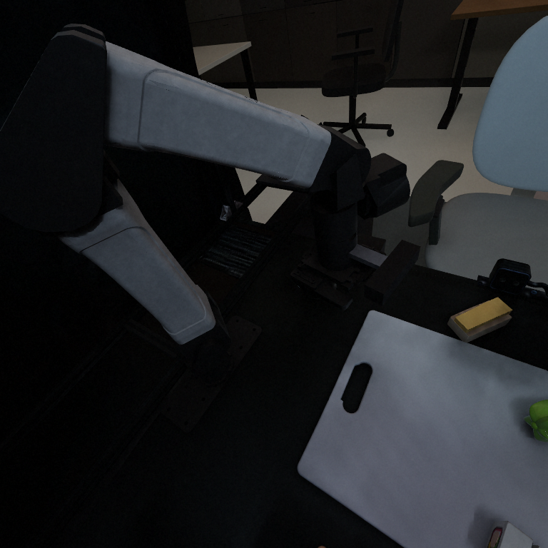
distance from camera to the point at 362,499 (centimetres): 33.9
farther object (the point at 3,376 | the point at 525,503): point at 3,376
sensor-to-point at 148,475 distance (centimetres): 40.3
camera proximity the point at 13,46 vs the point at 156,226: point at 13,46
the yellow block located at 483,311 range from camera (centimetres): 43.6
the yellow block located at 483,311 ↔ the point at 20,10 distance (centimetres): 73.4
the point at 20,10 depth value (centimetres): 35.1
